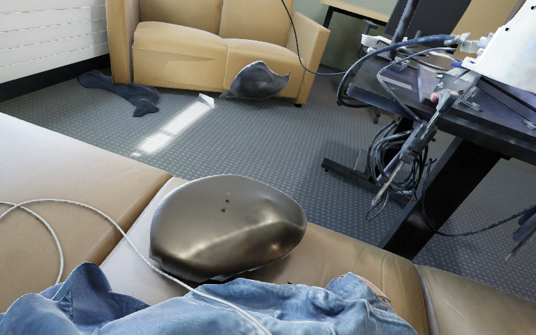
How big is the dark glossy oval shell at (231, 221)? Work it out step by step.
Real span ≈ 26.8 cm
Edges: (148, 251), (293, 200)
Span in pixels = √((293 − 148)² + (251 − 200)²) = 154 px
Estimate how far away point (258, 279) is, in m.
0.448
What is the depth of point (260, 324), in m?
0.302
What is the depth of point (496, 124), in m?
0.517
